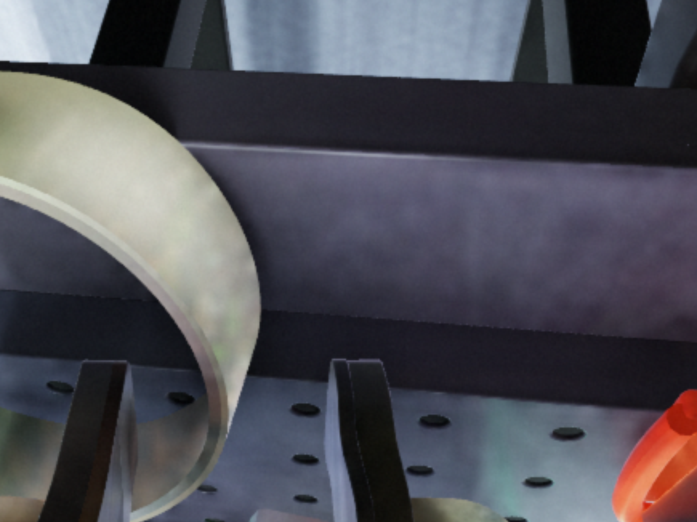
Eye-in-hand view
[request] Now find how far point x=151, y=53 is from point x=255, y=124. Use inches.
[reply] roughly 26.6in
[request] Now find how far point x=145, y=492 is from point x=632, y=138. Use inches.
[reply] roughly 4.0in
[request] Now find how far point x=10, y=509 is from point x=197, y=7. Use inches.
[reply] roughly 33.7in
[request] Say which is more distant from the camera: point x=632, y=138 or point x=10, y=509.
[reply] point x=632, y=138
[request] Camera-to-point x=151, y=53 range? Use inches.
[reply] roughly 30.3in
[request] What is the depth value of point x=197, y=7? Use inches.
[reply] roughly 35.3in
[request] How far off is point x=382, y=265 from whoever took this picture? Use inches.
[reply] roughly 6.1in
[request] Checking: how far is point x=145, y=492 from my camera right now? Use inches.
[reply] roughly 6.0in
